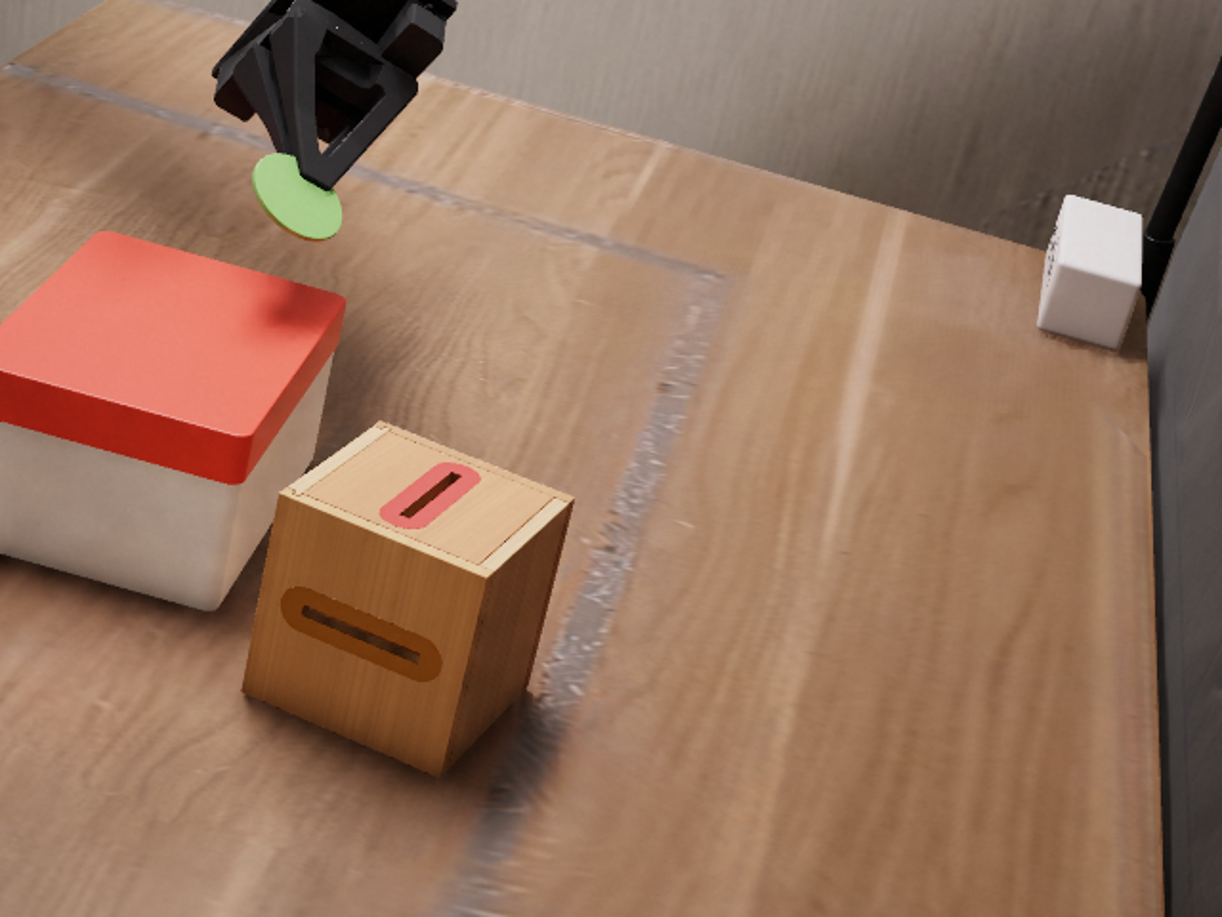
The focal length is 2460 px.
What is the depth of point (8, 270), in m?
1.214
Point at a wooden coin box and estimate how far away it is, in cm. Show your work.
Position in the image: (400, 520)
Endpoints: (345, 737), (458, 451)
Apparent span = sqrt((458 - 345)^2 + (737 - 451)^2) = 308 px
Physical span: about 11.8 cm
Distance = focal length * physical span / apparent span = 2460 * 11.8 / 308 = 94.2 cm
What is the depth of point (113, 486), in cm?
95.3
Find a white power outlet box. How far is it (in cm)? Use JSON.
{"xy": [1072, 304], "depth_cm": 145.4}
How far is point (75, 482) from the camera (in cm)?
95.5
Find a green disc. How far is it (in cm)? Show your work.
Position in the image: (310, 211)
Endpoints: (255, 165), (336, 233)
Apparent span = sqrt((336 - 255)^2 + (233 - 165)^2) = 106 px
Physical span: about 4.4 cm
Distance = focal length * physical span / apparent span = 2460 * 4.4 / 106 = 102.1 cm
